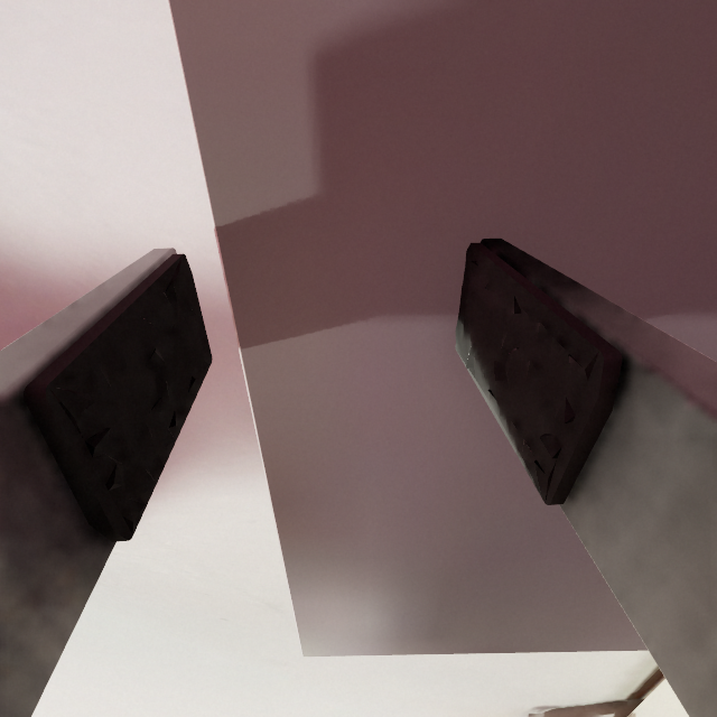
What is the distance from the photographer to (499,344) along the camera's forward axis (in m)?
0.063

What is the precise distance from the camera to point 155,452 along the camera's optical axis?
0.055m

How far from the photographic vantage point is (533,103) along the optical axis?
6.2 centimetres

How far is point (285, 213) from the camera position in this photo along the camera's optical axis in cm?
7.1

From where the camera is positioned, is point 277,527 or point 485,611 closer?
point 277,527

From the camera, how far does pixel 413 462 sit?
0.106m

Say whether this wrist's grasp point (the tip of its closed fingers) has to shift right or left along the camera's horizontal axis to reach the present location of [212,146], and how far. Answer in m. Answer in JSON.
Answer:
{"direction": "left", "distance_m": 0.019}

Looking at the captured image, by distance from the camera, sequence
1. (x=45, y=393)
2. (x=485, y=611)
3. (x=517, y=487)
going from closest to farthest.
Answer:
(x=45, y=393) < (x=517, y=487) < (x=485, y=611)

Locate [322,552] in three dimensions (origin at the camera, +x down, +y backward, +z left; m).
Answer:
(0.065, -0.128, 0.012)

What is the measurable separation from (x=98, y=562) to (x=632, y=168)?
10.0 cm

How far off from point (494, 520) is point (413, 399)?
56mm

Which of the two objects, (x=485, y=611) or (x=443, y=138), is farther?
(x=485, y=611)

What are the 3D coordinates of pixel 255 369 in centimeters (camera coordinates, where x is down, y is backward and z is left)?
(0.2, -8.9, 2.4)

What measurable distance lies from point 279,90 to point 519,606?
0.594 feet

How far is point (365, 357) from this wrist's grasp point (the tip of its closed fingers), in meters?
0.015

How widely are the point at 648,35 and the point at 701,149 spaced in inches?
0.85

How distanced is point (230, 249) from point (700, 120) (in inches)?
3.32

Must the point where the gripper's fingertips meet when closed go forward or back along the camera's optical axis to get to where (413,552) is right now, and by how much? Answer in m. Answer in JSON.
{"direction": "forward", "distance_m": 0.049}

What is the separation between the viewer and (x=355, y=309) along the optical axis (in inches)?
3.19

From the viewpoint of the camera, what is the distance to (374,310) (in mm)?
81

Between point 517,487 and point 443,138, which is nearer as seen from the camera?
point 443,138

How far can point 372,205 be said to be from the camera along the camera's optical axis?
70mm

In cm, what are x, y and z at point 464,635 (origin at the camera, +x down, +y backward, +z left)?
(11.7, -16.2, -4.5)

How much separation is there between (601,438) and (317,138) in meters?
0.061

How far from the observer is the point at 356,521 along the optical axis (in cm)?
11.9

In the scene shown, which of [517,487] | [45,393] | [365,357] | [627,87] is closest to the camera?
[45,393]

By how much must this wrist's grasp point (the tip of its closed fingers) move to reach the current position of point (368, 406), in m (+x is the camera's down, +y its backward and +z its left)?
(0.023, -0.015, -0.008)
